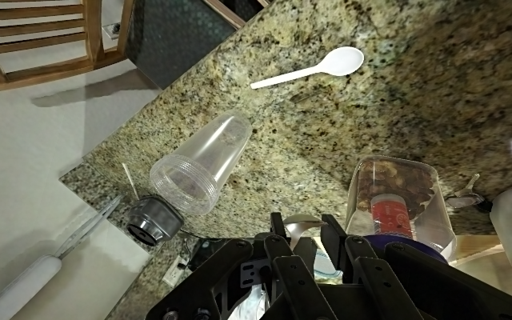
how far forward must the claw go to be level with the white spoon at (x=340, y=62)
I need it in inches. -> 6.3 in
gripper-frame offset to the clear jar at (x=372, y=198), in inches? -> right by 4.8 in, down by 0.9 in, forward by 5.2 in
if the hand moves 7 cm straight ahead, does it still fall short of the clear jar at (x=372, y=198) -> yes
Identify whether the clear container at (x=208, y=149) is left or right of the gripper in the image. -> left
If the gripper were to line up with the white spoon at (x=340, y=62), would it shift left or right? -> right
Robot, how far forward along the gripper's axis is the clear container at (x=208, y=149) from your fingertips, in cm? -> 15.8 cm
